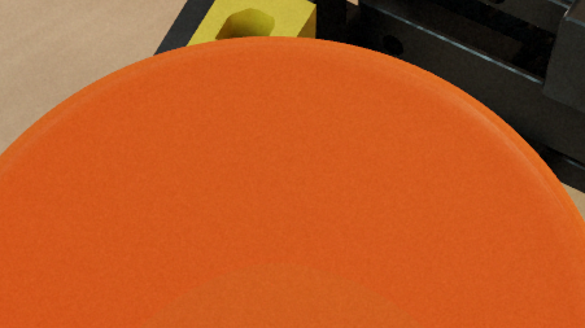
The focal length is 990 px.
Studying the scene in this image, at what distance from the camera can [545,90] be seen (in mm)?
212

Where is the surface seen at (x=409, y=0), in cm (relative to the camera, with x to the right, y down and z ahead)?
(2.8, -3.9, 23.6)

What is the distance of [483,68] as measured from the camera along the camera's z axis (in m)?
0.224

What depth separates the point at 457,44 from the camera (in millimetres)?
224

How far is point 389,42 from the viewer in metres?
0.240

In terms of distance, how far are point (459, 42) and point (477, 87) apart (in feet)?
0.041

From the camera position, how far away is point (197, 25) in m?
0.209

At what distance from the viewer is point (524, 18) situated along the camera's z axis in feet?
0.706

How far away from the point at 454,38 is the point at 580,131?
0.035 metres

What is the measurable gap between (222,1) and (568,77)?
75 mm

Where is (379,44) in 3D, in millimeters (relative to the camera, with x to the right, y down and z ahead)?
(21, -29, 240)

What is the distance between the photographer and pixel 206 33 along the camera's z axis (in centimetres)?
20.8

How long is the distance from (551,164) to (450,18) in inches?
1.76

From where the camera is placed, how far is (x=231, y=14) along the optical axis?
0.208 m

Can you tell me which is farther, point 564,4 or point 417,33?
point 417,33

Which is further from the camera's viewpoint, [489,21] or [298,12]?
[489,21]

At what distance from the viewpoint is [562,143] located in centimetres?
22.6

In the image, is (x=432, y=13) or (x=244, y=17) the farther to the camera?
(x=432, y=13)

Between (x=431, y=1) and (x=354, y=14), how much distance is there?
0.020 m

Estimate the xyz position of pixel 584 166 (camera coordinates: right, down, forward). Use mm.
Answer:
(71, 1, 237)
